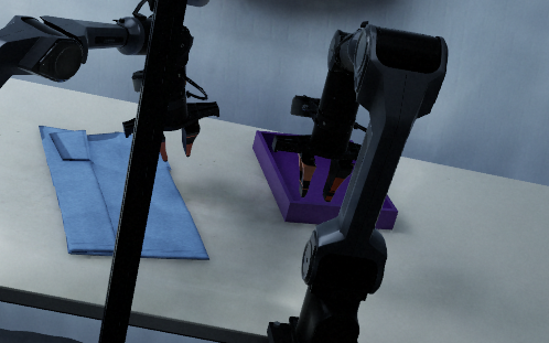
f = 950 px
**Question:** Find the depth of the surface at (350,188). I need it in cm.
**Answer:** 116.3

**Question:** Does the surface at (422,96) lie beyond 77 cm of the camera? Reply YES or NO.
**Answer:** YES.

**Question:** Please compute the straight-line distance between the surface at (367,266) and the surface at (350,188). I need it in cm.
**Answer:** 10.9

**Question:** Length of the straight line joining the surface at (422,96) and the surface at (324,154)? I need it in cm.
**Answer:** 33.6

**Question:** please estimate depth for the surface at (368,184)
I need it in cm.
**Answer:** 112.1

